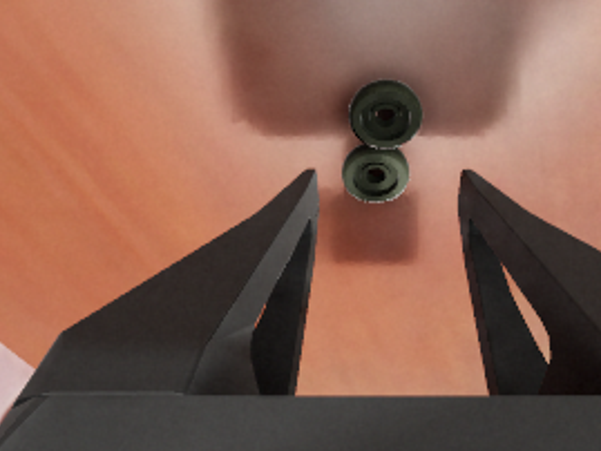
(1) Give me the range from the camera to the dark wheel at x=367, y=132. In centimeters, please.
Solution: That's 16.0 centimeters.
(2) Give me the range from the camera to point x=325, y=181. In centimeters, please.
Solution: That's 18.9 centimeters.
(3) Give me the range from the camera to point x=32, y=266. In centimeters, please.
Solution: That's 25.4 centimeters.
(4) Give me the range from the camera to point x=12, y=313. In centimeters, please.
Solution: That's 28.6 centimeters.
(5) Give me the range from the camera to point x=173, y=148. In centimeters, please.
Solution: That's 18.8 centimeters.
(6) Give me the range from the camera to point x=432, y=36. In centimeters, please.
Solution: That's 13.5 centimeters.
